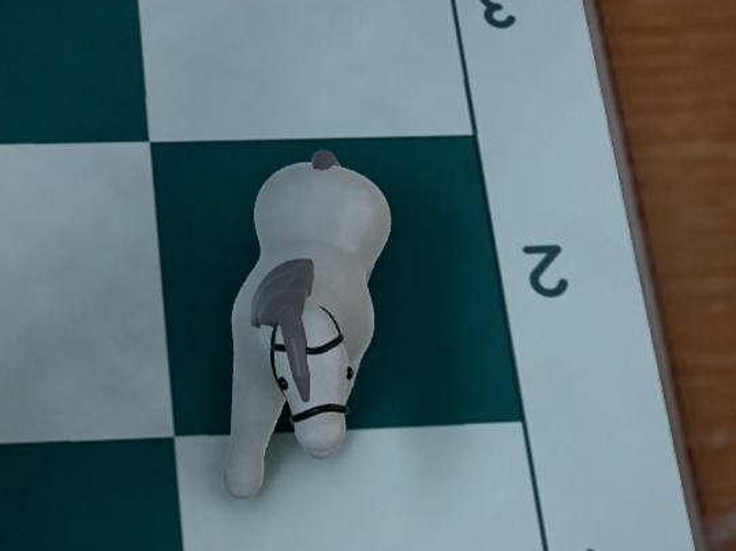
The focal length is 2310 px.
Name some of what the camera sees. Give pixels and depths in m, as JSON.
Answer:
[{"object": "grey toy horse", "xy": [310, 255], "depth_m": 0.342}]

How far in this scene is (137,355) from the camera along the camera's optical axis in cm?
37.7

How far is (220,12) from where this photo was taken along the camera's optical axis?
416 mm

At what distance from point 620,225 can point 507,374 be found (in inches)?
1.48

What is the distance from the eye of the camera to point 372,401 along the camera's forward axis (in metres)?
0.38

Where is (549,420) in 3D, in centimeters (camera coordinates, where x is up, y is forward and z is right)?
(-2.4, 38.1, 3.0)

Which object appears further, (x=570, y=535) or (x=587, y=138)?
(x=587, y=138)

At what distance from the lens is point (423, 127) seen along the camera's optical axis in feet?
1.34

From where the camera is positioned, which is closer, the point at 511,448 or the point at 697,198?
the point at 511,448

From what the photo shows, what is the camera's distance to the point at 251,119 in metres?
0.41

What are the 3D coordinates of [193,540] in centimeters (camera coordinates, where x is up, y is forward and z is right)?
(-4.2, 36.1, -2.7)

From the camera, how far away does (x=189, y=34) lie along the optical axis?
41.2cm

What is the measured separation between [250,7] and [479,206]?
57 mm

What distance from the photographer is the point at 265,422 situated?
0.35 meters

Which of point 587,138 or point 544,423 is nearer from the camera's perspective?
point 544,423

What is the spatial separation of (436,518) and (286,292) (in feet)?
0.19

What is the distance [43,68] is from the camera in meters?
0.40
